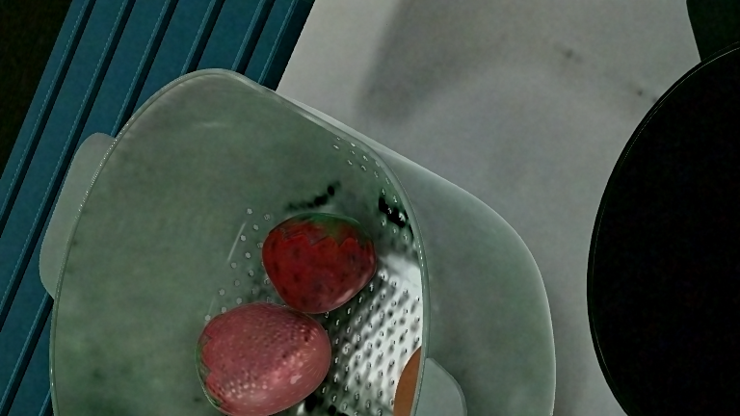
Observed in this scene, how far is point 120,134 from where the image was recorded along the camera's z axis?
0.790 metres

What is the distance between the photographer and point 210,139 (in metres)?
0.801

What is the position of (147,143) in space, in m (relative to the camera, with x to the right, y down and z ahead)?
(-0.095, -0.027, 0.797)

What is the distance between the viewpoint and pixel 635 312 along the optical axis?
0.511m

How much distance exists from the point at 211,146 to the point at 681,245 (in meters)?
0.321

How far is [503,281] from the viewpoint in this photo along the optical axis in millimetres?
634

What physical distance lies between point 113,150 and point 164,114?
0.096 feet

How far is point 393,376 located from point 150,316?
12.7 cm

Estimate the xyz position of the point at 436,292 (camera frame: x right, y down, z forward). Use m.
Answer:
(0.022, 0.027, 0.606)

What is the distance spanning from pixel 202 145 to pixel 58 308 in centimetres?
9.3

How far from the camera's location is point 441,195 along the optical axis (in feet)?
2.120

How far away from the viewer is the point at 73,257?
0.806m

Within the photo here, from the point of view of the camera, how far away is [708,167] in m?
0.522

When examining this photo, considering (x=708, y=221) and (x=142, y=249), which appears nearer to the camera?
(x=708, y=221)

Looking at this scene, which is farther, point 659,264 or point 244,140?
point 244,140

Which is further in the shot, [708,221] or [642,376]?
[708,221]

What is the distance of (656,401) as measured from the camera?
1.619 ft

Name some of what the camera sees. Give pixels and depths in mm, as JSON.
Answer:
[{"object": "pink strawberry", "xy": [259, 379], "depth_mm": 770}]
